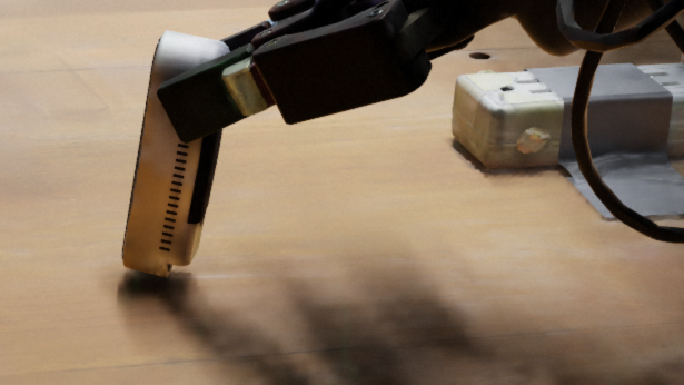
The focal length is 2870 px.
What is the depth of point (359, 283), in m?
1.026
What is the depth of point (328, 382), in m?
0.944
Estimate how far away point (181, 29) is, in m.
1.301
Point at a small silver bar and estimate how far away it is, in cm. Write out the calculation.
Pixel: (160, 216)
Edge pixels: (137, 149), (216, 161)
Size in pixels = √((216 − 137)² + (161 − 149)²) = 80 px
Physical size ≈ 2.8 cm
Depth = focal length × physical size ÷ size in pixels = 2870 × 2.8 ÷ 80 = 100.4 cm
